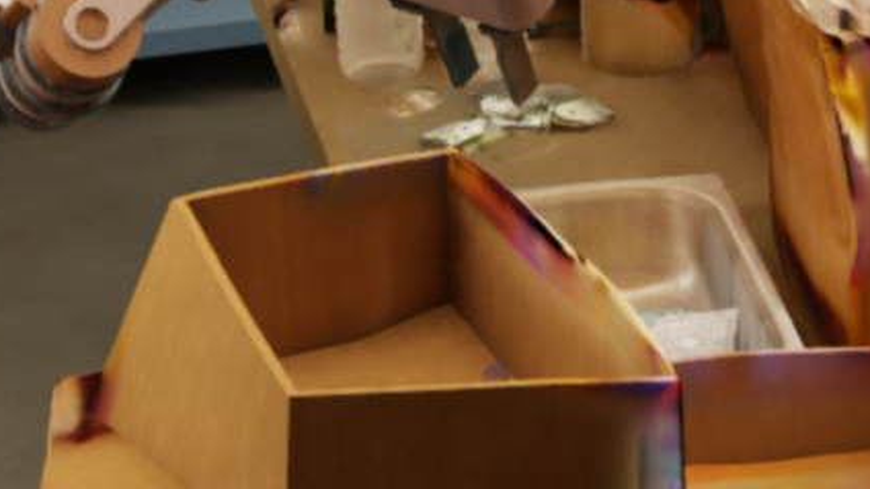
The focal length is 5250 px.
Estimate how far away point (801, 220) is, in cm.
322.5
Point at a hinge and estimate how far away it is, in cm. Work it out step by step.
Pixel: (440, 140)
Edges: (418, 135), (483, 135)
Apparent size = 483 - 418 = 65 px
Actual size: about 4.5 cm
Distance = focal length * actual size / apparent size = 5250 * 4.5 / 65 = 363.5 cm
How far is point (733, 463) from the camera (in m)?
2.92
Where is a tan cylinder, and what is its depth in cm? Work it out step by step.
Pixel: (665, 44)
Edges: (581, 20), (699, 20)
Apparent size = 699 - 581 = 118 px
Actual size: about 8.4 cm
Distance = focal length * actual size / apparent size = 5250 * 8.4 / 118 = 373.7 cm
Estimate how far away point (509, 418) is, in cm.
256.0
